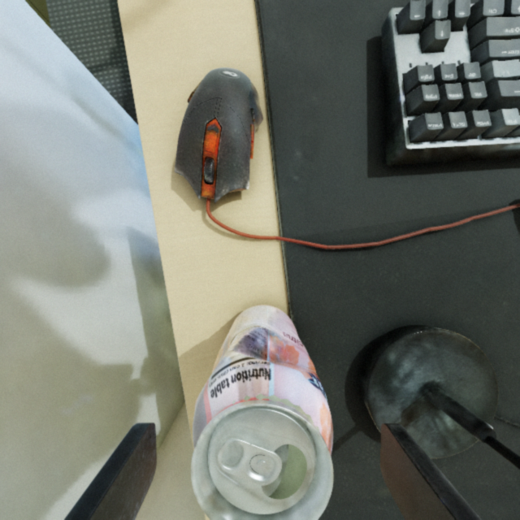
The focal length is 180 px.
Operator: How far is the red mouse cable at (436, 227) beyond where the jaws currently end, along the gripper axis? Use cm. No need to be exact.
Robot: 9 centimetres.
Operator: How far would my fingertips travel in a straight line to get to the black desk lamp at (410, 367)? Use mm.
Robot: It measures 159 millimetres.
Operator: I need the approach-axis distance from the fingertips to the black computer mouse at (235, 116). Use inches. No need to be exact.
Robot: It's 3 inches.
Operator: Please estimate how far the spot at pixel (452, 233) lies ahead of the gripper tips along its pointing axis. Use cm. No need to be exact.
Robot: 10 centimetres ahead.
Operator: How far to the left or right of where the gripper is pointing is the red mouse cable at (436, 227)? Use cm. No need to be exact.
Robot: That's 17 centimetres right.
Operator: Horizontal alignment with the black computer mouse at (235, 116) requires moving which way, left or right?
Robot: Should be left.
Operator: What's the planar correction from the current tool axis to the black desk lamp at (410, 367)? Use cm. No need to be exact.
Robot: It's 13 centimetres right and 3 centimetres down.
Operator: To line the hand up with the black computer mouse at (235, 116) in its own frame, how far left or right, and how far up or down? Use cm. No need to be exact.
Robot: It's 2 centimetres left and 19 centimetres up in the gripper's frame.
